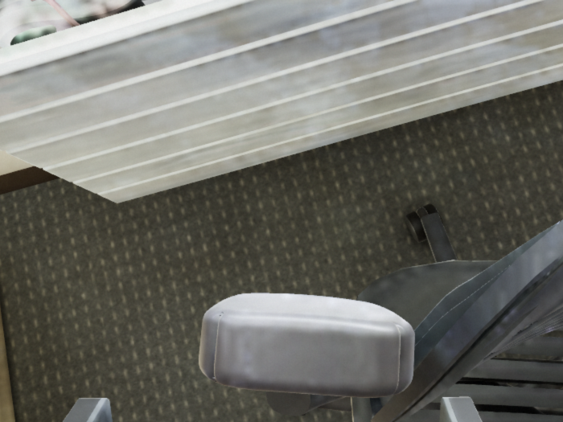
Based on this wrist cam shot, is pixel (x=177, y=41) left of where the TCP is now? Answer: Yes.
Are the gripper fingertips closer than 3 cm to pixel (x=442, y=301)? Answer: No.
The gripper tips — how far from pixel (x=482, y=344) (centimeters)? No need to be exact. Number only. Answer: 7
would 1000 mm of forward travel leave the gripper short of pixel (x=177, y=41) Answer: No.
